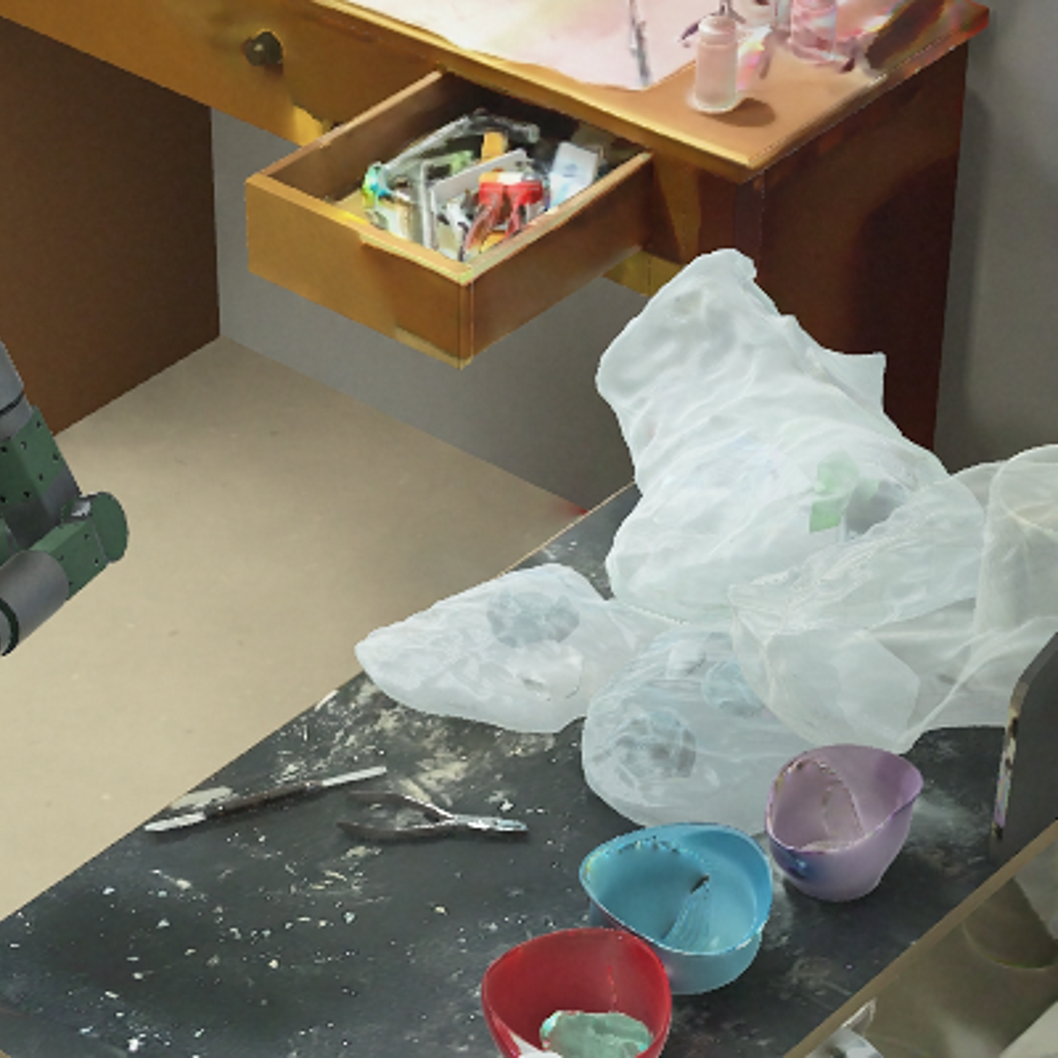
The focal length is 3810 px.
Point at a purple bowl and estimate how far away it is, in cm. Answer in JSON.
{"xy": [818, 802], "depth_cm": 271.0}
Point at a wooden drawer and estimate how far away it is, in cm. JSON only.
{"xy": [443, 257], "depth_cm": 359.0}
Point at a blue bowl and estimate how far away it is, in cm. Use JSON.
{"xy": [712, 897], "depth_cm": 264.0}
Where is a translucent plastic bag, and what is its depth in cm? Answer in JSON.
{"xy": [546, 673], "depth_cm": 284.6}
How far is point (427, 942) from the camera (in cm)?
264.5
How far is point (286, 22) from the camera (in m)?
4.014
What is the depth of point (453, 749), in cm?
281.7
